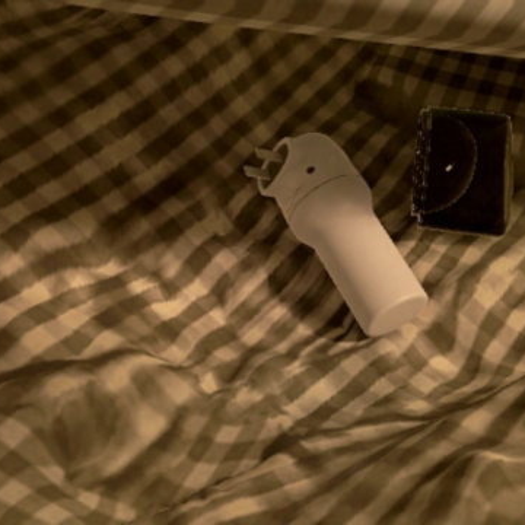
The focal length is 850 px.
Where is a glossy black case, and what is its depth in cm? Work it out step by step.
Location: (467, 193)
Edges: (414, 166), (511, 176)
Apparent span = √((511 − 414)² + (176 − 166)²) = 98 px
Physical span ≈ 5.0 cm
Depth = focal length × physical span ÷ apparent span = 850 × 5.0 ÷ 98 = 43.4 cm
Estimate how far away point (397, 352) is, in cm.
40.7
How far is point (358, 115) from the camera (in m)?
0.506
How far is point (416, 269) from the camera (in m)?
0.435
